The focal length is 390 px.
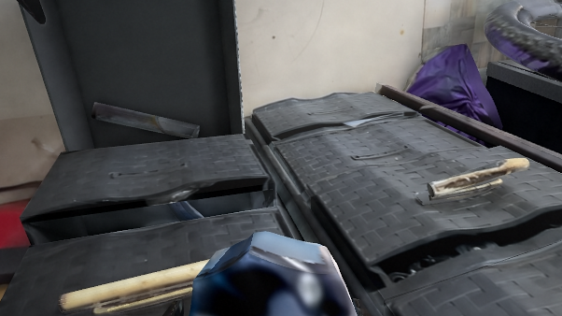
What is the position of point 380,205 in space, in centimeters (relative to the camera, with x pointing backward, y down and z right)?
(-44.5, 5.5, 11.5)

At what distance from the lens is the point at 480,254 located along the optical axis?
35.3 centimetres

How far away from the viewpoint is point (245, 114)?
2.714 ft

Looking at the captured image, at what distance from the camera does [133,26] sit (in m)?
0.685

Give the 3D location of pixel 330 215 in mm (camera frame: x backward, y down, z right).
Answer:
(-440, 66, 56)

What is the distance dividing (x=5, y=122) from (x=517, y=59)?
0.886 meters

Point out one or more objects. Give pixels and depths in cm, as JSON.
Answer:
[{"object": "short grey tube", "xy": [150, 124], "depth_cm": 72.7}, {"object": "mountain bike wheel", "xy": [513, 19], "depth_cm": 67.4}]

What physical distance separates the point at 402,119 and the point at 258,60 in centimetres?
31.1

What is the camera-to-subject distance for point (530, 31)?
599mm

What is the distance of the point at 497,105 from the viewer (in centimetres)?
93.9

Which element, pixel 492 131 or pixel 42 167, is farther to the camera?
pixel 42 167

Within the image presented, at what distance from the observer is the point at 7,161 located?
735mm

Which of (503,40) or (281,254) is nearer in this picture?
(281,254)

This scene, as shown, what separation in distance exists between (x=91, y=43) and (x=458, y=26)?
772mm

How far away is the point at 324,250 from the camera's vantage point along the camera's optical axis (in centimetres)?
12.6

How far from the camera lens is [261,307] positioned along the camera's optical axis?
0.109m
